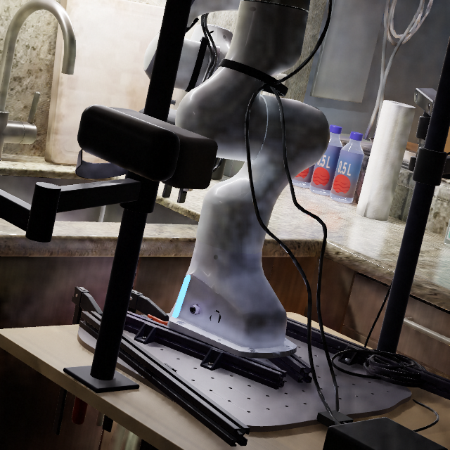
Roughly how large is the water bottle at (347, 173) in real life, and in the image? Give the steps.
Physical size ≈ 17.7 cm
Edges: (340, 202), (357, 132)
Size in the image = √((357 − 340)² + (202 − 132)²) = 72 px
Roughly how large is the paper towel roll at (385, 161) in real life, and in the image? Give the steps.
Physical size ≈ 28.0 cm
Edges: (371, 218), (400, 102)
Size in the image = √((400 − 371)² + (218 − 102)²) = 120 px
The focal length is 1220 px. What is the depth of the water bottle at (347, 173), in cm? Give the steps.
Depth = focal length × physical size ÷ size in the image = 1220 × 17.7 ÷ 72 = 299.9 cm
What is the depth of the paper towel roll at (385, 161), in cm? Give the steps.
Depth = focal length × physical size ÷ size in the image = 1220 × 28.0 ÷ 120 = 284.7 cm
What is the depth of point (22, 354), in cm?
184.5
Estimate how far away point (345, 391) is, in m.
1.93
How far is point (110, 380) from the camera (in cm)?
176.2
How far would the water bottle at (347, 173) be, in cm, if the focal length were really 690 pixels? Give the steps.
Depth = focal length × physical size ÷ size in the image = 690 × 17.7 ÷ 72 = 169.6 cm
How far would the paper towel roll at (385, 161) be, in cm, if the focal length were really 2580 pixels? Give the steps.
Depth = focal length × physical size ÷ size in the image = 2580 × 28.0 ÷ 120 = 602.0 cm
